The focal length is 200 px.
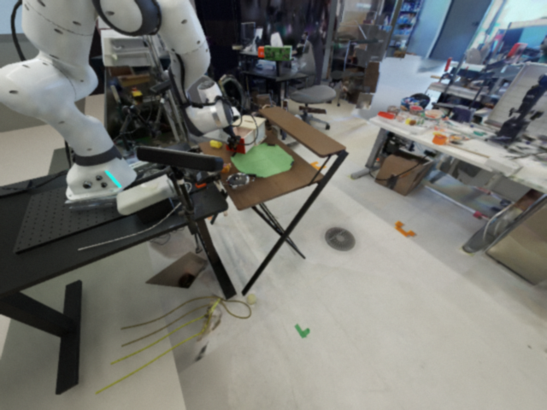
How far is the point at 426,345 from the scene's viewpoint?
109.4 centimetres

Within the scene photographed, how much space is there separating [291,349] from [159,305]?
2.668ft

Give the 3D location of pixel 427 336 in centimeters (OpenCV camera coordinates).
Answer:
(84.7, 72.0, 112.5)

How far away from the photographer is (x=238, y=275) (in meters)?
1.376

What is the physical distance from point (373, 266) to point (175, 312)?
4.306ft

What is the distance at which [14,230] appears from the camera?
0.687 m

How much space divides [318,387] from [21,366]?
1.477m

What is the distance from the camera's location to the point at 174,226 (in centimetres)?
70.6

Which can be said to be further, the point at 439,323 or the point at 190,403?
the point at 439,323

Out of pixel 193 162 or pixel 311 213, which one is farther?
pixel 311 213

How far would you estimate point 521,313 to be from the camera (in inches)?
47.64

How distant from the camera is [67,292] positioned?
3.985 feet

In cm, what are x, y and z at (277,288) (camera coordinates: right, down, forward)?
(2.5, 53.4, 131.4)

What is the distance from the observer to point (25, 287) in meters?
0.559

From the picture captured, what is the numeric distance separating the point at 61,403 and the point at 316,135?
5.647ft

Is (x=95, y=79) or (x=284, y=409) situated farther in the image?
(x=284, y=409)

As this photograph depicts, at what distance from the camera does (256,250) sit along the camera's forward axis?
1.516 metres
